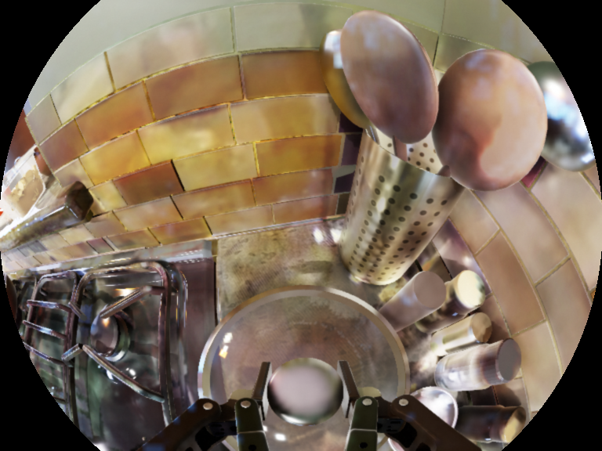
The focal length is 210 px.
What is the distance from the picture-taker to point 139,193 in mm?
208

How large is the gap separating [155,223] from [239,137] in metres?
0.184

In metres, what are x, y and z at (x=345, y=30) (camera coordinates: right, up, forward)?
(0.022, 0.098, 0.070)

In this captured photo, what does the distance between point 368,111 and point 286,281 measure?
21.8 centimetres

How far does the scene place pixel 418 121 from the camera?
91 millimetres

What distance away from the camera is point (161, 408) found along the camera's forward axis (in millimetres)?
145

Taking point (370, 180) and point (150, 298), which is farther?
point (150, 298)

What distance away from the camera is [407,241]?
180 millimetres

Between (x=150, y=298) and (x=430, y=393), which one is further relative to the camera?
(x=150, y=298)

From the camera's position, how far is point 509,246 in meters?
0.123

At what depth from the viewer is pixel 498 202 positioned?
133mm

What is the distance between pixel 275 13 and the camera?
0.359ft

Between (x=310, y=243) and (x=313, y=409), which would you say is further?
(x=310, y=243)

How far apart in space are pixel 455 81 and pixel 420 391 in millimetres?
266

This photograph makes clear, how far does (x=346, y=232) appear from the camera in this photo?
24.6 centimetres

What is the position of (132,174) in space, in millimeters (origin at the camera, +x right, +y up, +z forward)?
(-201, 61, 187)

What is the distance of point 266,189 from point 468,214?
244 mm
